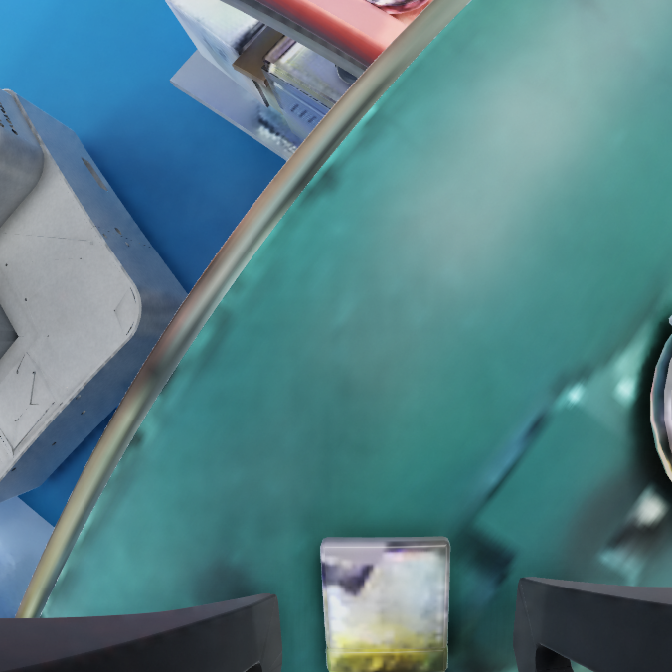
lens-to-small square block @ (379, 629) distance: 8.6 cm
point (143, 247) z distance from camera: 75.9 cm
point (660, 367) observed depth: 7.9 cm
